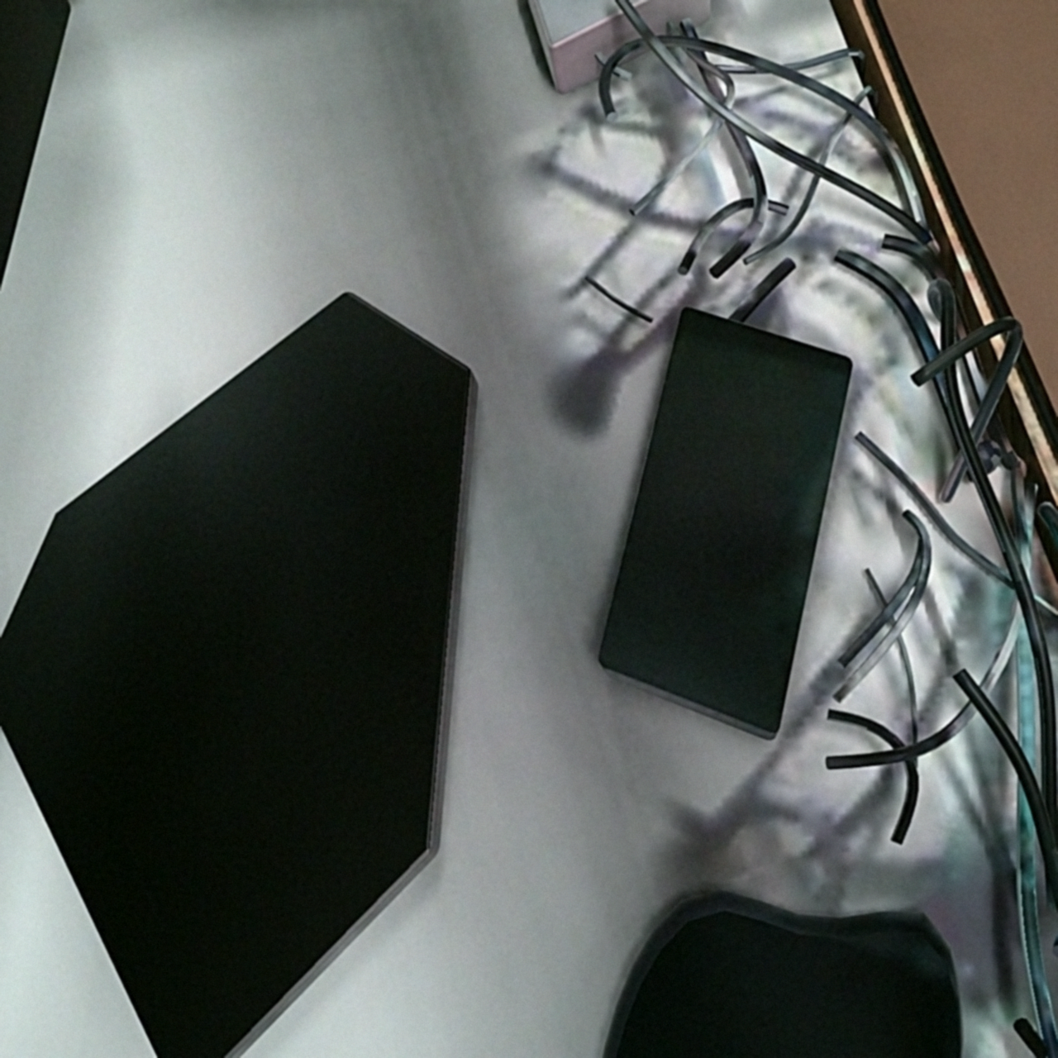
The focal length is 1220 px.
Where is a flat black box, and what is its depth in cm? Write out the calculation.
Pixel: (729, 384)
Edge pixels: (685, 707), (775, 333)
Size in the image = √((775 - 685)² + (707 - 333)²) = 385 px
Physical size ≈ 15.1 cm
Distance from the camera = focal length × physical size / size in the image = 1220 × 15.1 / 385 = 47.8 cm
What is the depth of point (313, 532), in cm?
50.0
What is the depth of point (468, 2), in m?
0.58
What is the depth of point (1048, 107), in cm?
50.4
